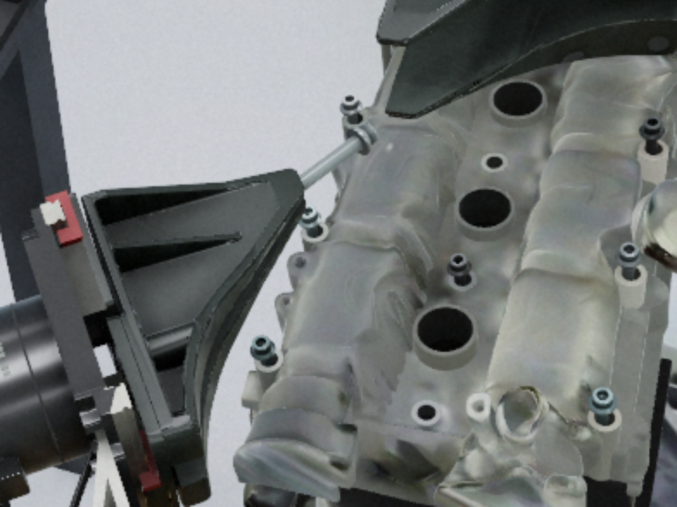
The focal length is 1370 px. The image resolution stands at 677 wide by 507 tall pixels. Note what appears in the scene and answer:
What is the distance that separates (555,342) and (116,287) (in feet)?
0.828

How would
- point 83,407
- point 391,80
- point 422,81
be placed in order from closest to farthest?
point 83,407 < point 422,81 < point 391,80

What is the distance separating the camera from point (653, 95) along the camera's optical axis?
73.6 cm

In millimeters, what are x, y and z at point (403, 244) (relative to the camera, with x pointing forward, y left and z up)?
(687, -32, 5)

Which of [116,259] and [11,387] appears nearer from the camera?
[11,387]

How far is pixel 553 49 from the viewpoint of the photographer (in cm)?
53.8

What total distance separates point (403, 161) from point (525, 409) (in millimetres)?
173

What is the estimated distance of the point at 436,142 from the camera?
72.5 cm

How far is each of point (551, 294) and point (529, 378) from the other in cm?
5.0

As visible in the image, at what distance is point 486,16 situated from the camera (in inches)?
21.53

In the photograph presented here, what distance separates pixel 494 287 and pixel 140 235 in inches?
10.05

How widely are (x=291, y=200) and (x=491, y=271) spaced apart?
0.225 meters

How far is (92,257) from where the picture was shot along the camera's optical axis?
44.8cm

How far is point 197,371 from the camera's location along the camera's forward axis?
1.442 feet

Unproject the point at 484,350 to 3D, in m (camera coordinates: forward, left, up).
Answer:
(0.665, -0.070, -0.047)

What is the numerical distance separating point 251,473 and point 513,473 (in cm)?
12.6

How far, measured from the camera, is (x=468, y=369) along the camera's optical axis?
2.161 ft

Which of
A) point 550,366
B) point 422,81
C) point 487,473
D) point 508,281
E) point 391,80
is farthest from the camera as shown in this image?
point 391,80

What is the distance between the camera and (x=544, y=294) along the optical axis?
65.1cm

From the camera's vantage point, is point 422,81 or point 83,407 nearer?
point 83,407

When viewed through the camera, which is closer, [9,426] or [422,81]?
[9,426]

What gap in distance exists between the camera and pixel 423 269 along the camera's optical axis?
69.3cm

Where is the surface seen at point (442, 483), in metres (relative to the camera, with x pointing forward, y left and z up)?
(0.592, -0.045, -0.099)
